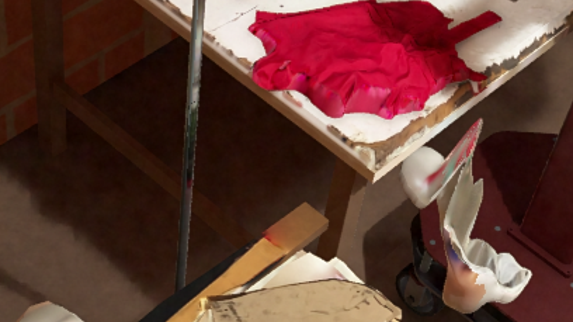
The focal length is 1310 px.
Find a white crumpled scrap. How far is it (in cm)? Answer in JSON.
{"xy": [506, 280], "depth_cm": 255.3}
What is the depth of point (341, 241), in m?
2.580
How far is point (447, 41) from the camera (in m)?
2.411
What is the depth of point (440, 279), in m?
2.873
